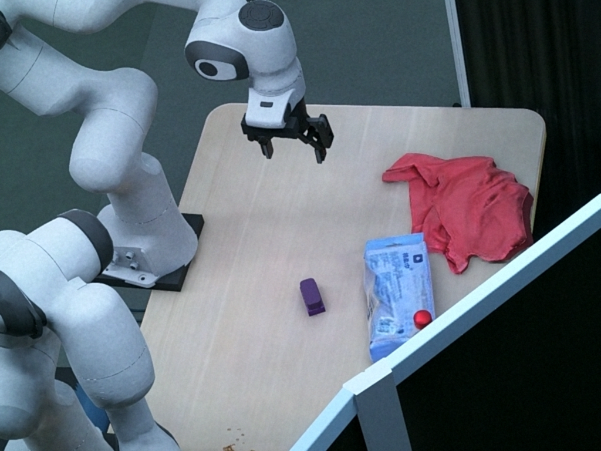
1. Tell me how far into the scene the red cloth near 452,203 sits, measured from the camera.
3.06 m
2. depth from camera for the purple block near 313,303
3.00 m
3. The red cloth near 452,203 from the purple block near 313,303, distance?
0.32 m
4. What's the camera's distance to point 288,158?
3.28 m
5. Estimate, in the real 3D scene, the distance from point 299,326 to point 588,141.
0.74 m
